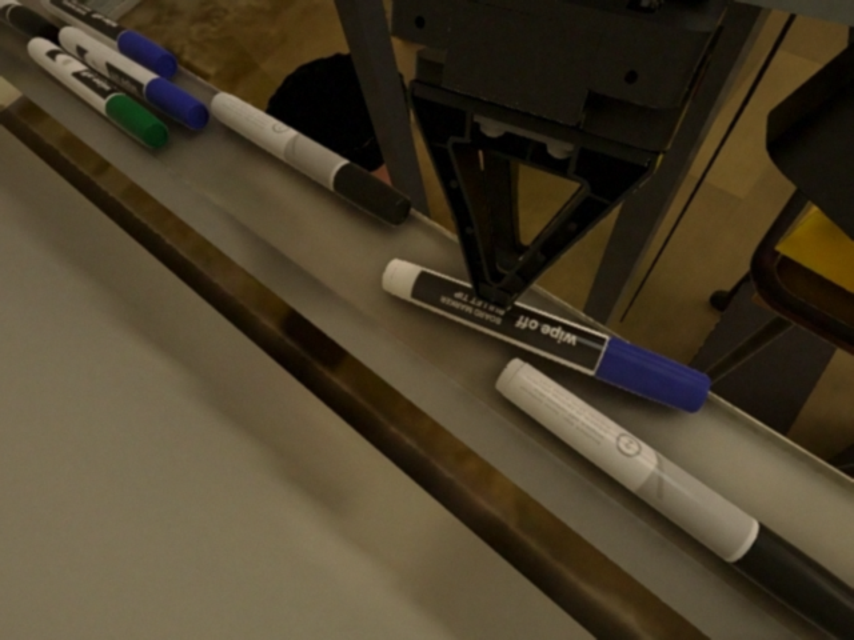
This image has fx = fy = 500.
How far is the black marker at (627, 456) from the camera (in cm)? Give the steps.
True size ≈ 1.7 cm
Endpoints: (613, 477), (640, 440)
Apparent size = √((640 − 613)² + (477 − 440)²) = 46 px
Depth = focal length × true size ÷ apparent size = 500 × 1.7 ÷ 46 = 18.5 cm
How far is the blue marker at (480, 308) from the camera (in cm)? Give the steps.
True size ≈ 9.9 cm
Endpoints: (385, 270), (602, 357)
Apparent size = √((602 − 385)² + (357 − 270)²) = 234 px
Depth = focal length × true size ÷ apparent size = 500 × 9.9 ÷ 234 = 21.2 cm
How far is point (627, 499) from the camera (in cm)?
19.0
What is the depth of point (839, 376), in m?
0.95
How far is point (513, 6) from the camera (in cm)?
9.6
